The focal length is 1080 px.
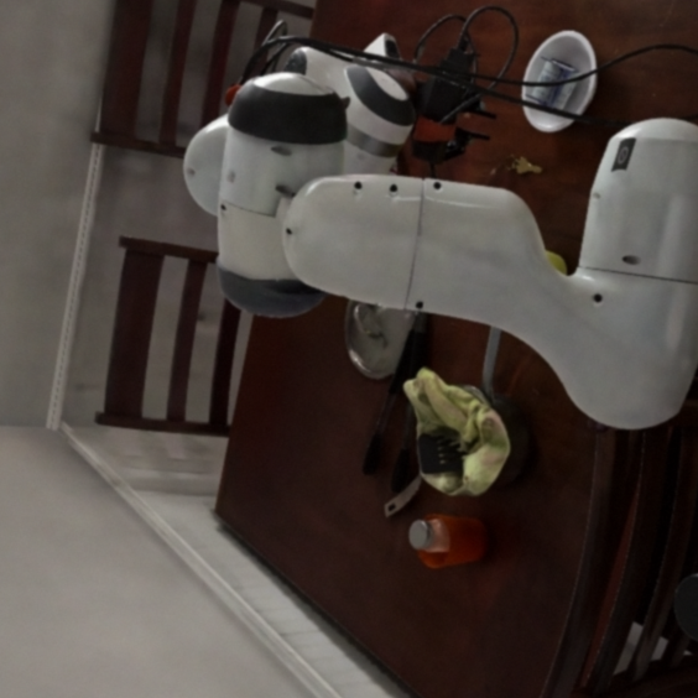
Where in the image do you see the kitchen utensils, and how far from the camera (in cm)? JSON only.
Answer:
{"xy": [371, 456], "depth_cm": 181.4}

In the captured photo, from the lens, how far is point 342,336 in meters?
1.935

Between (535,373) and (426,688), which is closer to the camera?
(535,373)

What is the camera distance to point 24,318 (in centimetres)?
253.9

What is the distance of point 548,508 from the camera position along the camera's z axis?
4.930 feet

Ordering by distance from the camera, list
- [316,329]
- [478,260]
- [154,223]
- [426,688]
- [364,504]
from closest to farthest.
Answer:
[478,260]
[426,688]
[364,504]
[316,329]
[154,223]

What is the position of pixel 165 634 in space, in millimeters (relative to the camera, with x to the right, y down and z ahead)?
(-301, 467, 1760)

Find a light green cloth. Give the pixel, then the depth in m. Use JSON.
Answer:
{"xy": [442, 404], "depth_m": 1.539}

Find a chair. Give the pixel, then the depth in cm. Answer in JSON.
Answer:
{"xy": [144, 290], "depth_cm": 231.6}

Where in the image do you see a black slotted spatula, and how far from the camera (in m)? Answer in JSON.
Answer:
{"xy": [430, 467], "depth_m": 1.560}

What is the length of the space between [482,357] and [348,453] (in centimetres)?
36.9

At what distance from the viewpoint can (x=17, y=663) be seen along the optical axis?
1573 mm

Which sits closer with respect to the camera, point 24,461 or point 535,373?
point 535,373

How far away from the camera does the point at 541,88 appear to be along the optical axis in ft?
4.940

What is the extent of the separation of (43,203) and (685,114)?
5.202ft

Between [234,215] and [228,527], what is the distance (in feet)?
4.594

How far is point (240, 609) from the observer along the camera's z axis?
74.58 inches

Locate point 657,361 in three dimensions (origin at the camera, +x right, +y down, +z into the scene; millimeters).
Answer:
(245, 10, 865)

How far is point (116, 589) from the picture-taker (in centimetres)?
187.7

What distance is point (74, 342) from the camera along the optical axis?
2625 mm

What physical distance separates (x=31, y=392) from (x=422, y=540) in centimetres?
137.8
